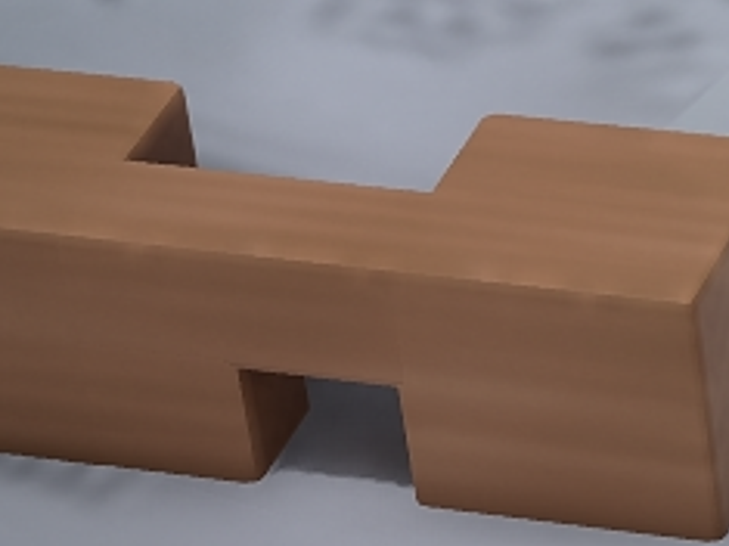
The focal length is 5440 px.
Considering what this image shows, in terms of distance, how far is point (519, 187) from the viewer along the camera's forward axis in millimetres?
336

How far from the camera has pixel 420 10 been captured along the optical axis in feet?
1.284

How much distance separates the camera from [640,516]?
334 mm

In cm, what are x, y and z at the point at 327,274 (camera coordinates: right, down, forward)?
(-0.2, 0.0, 33.3)

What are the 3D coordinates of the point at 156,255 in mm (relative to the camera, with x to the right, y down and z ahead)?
(-13, -1, 337)

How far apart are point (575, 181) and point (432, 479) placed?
0.068 feet

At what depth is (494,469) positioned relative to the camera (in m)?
0.336

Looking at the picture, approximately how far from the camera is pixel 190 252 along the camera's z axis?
33.6 cm

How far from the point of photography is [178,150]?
352 mm

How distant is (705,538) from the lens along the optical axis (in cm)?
33.3

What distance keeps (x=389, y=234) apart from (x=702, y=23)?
0.189 ft

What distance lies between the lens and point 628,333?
0.326 meters

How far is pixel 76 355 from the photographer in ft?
1.129

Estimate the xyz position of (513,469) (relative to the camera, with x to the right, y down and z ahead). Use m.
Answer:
(0.009, 0.012, 0.336)
